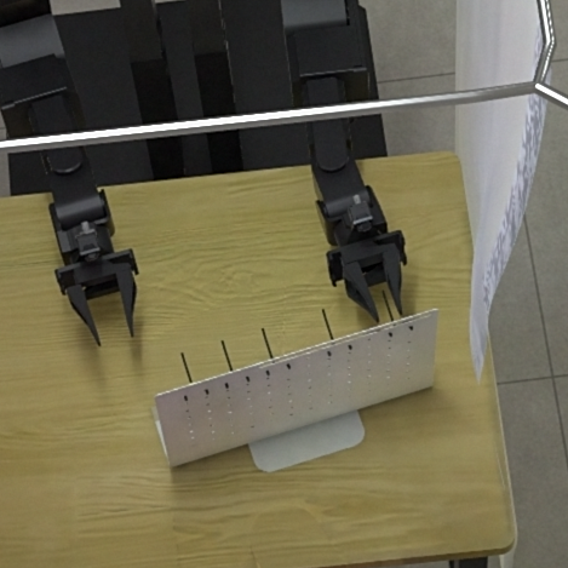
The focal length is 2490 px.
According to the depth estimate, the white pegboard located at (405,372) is 10.3 ft from the camera.
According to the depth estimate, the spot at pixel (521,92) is 7.0 ft from the camera.
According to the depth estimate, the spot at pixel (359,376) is 10.2 ft from the camera.
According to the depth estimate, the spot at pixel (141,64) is 12.0 ft from the camera.
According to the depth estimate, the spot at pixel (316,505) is 10.4 ft from the camera.
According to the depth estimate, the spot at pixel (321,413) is 10.5 ft from the camera.
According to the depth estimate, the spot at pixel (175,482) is 10.5 ft from the camera.
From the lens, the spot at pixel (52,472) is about 10.5 ft away.
